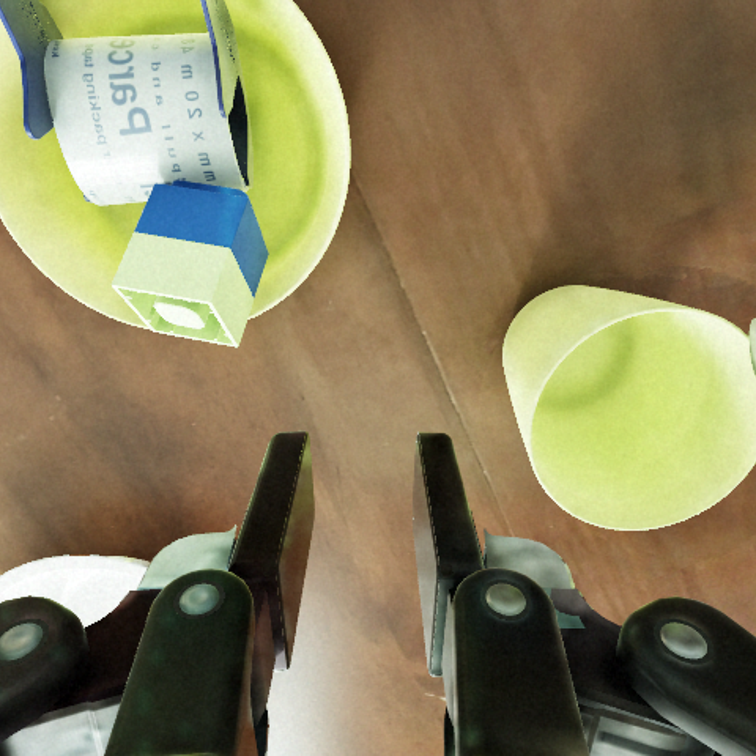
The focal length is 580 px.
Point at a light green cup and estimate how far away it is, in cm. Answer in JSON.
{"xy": [607, 403], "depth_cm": 25.5}
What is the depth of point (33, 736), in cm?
6.2
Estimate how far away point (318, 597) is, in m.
0.305
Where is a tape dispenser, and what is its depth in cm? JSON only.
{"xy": [166, 106], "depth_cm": 17.6}
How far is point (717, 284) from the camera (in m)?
0.250
